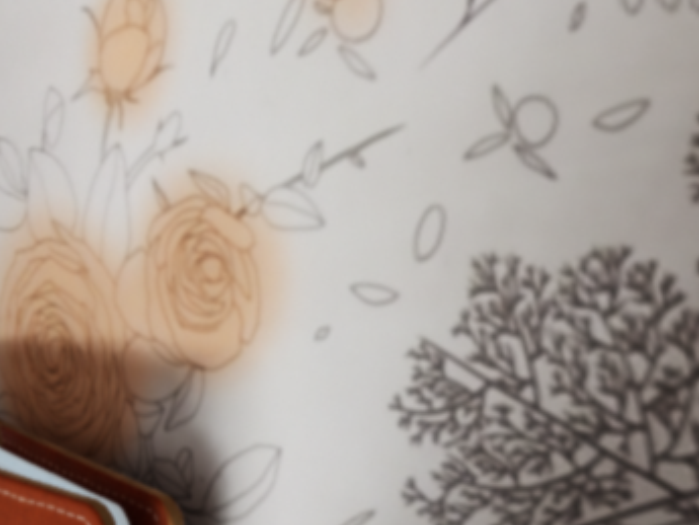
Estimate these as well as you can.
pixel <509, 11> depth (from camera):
13.3 cm
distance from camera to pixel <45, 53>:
19.6 cm
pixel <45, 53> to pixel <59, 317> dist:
4.5 cm
